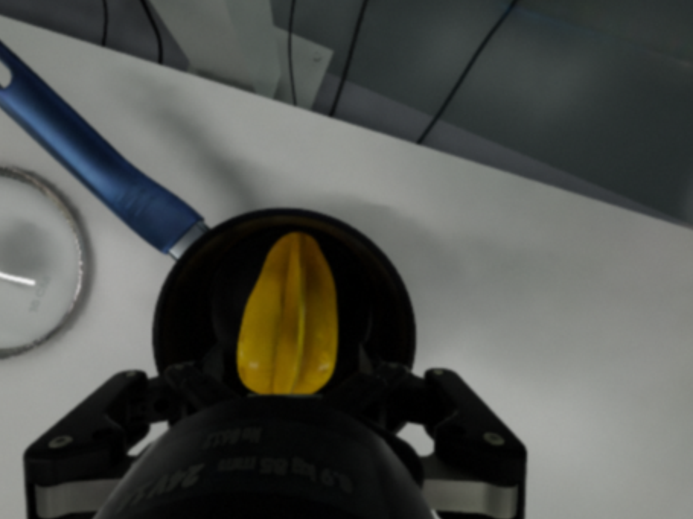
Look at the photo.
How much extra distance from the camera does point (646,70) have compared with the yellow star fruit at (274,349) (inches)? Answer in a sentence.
The depth gap between the yellow star fruit at (274,349) and the farther point (646,70) is 36.2 inches.
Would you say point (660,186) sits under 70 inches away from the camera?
Yes.
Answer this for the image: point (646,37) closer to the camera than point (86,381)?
No.
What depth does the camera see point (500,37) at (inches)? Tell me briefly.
In camera coordinates, point (500,37) has a depth of 42.7 inches.
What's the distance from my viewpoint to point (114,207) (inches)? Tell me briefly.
Along the camera's viewing axis, point (114,207) is 7.2 inches out.
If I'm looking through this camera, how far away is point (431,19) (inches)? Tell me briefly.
Point (431,19) lies at roughly 41.4 inches from the camera.
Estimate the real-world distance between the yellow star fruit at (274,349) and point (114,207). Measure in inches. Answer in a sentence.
Measured point to point, the yellow star fruit at (274,349) and point (114,207) are 5.6 inches apart.
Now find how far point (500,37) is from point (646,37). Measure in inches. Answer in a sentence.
The real-world distance between point (646,37) and point (500,37) is approximately 18.0 inches.
